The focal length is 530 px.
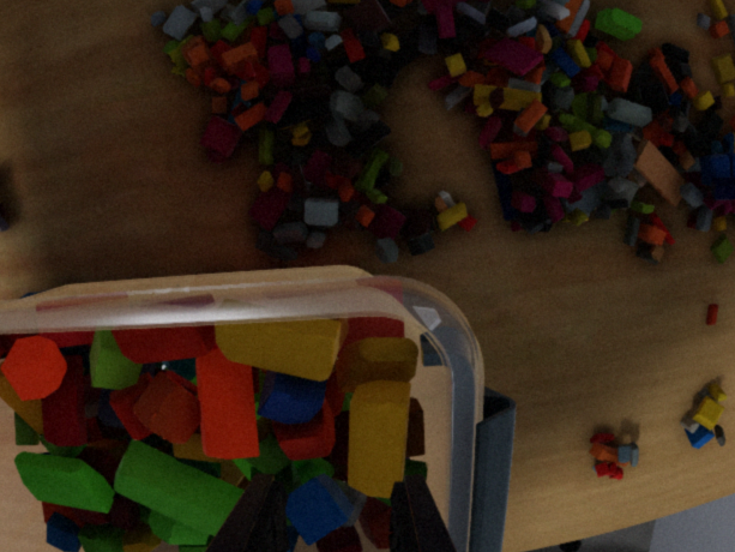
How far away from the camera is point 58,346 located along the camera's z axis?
195 millimetres

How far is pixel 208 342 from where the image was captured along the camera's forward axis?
0.179m

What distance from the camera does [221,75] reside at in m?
0.248

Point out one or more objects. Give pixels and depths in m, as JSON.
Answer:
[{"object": "boxed red-orange brick", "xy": [44, 373], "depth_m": 0.180}, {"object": "yellow brick", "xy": [377, 418], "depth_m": 0.175}]

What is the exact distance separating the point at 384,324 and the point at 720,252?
227 millimetres

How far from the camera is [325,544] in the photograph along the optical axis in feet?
0.716

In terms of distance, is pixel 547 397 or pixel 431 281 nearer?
pixel 431 281

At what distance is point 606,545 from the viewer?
4.145 feet

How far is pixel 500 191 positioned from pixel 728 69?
6.70 inches

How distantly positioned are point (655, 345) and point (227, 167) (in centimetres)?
27.7

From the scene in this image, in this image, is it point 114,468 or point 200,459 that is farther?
point 114,468

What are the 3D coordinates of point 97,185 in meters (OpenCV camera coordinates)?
(-0.150, -0.051, 0.266)

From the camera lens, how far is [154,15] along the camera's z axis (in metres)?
0.238

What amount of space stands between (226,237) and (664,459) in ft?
1.084

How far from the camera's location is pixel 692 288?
291 millimetres

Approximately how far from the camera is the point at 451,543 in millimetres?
69

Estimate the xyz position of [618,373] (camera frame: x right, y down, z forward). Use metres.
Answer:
(0.158, 0.061, 0.304)

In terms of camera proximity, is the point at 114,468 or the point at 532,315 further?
the point at 532,315
